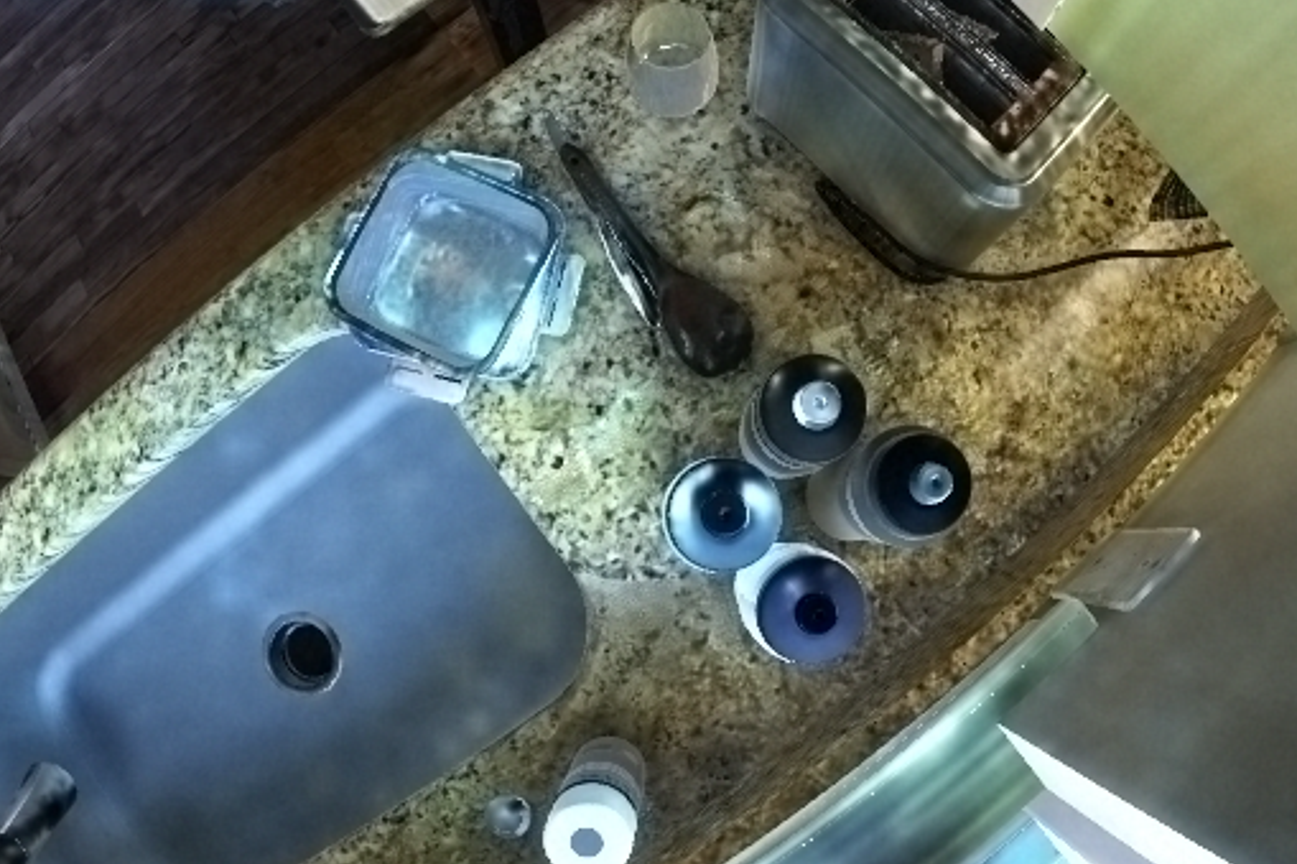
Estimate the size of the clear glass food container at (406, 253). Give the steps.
Real size ≈ 16.0 cm
Edges: (397, 349), (485, 173)
Size in pixels = sqrt((485 - 397)^2 + (349 - 173)^2) = 197 px
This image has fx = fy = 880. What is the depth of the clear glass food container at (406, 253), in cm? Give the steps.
Depth = focal length * real size / size in pixels = 880 * 16.0 / 197 = 71.5 cm
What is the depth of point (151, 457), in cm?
76.0
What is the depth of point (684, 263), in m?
0.758
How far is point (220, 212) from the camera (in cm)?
181.6
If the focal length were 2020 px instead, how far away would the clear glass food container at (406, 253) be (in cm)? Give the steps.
Depth = focal length * real size / size in pixels = 2020 * 16.0 / 197 = 164.1 cm
